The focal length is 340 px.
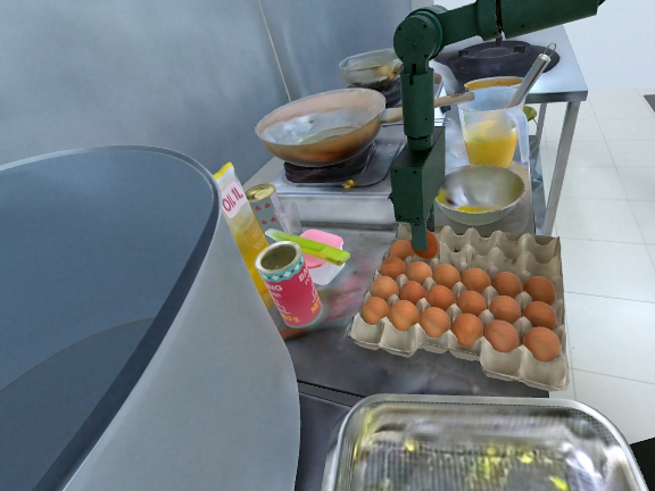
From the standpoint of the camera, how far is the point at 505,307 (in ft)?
1.51

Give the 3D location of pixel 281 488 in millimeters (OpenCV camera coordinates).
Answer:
(-32, 180, 257)

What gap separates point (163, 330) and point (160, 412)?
35mm

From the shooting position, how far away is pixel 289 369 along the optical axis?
1.084ft

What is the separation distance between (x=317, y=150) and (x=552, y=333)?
51.6 centimetres

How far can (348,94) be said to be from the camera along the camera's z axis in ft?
2.88

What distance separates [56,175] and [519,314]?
0.60 m

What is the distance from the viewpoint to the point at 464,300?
0.49 metres

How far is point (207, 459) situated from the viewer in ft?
0.58

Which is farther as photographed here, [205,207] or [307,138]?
[307,138]

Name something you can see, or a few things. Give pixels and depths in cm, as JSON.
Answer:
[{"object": "wok", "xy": [363, 111], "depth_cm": 86.6}, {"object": "silver metal bowl", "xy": [467, 205], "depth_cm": 74.3}, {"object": "brown egg", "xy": [401, 316], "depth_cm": 50.0}, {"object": "red open tin can", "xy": [282, 284], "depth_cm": 53.3}]

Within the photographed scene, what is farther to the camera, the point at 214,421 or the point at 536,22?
the point at 536,22

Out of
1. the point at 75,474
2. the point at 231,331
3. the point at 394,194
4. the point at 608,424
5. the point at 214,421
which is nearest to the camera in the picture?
the point at 75,474

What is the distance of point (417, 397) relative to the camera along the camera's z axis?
1.249ft

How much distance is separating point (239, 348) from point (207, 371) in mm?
38

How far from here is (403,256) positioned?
0.61 m

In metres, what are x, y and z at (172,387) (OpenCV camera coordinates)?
(-0.067, 0.063, 0.160)

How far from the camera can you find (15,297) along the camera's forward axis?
47.3cm
